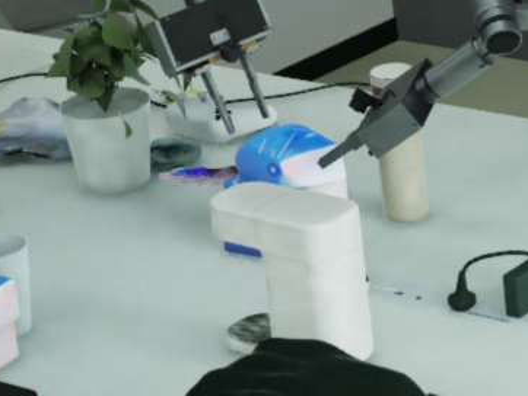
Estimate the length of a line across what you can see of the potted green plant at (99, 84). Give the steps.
Physical size ≈ 27.2 cm
Opposite edges: (92, 192), (104, 10)
Apparent size = √((104 - 92)² + (192 - 10)²) = 182 px
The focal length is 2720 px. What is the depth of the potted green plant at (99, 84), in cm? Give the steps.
Depth = focal length · physical size / apparent size = 2720 · 27.2 / 182 = 406.5 cm
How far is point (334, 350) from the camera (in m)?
3.207
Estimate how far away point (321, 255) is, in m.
3.328
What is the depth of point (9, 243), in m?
3.610
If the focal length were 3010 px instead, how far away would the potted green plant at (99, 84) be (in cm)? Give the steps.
Depth = focal length · physical size / apparent size = 3010 · 27.2 / 182 = 449.8 cm
